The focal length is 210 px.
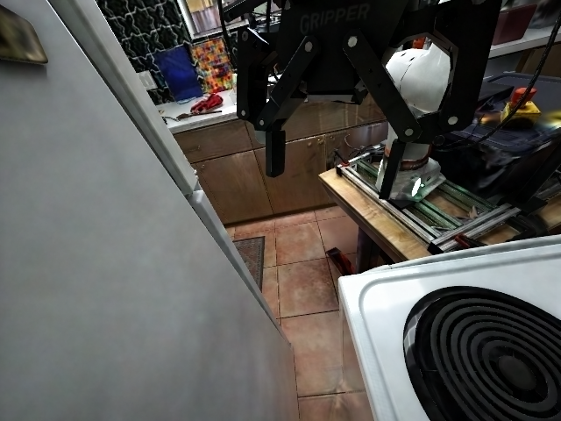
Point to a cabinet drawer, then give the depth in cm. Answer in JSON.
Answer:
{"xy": [225, 135], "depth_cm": 127.6}

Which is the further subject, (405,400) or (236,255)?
(236,255)

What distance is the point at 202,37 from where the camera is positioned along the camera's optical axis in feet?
4.751

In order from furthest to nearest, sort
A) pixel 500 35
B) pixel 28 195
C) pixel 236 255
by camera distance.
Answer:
1. pixel 500 35
2. pixel 236 255
3. pixel 28 195

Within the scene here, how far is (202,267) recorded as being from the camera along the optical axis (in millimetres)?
330

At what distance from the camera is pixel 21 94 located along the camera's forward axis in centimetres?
14.0

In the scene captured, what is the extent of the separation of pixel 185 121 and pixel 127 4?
2.874 ft

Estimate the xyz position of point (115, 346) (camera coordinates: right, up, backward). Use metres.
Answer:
(-0.135, -0.112, -0.170)

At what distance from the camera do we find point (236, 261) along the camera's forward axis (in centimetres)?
49.2

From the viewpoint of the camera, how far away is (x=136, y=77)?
0.833 ft

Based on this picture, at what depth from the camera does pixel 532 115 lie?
0.545 metres

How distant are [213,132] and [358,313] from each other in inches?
48.63

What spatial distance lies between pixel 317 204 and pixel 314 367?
108.1 centimetres

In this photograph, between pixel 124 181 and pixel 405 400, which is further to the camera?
pixel 405 400

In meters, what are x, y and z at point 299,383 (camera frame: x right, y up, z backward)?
(0.089, -0.821, -0.987)

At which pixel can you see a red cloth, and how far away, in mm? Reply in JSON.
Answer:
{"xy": [216, 101], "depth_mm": 1298}

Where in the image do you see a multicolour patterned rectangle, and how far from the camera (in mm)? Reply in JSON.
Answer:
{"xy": [216, 65], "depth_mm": 1528}

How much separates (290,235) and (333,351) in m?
0.804

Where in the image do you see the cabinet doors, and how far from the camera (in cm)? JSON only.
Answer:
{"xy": [238, 203], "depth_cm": 164.4}

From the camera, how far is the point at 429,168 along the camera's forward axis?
2.109ft

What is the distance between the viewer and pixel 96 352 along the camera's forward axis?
0.512 feet
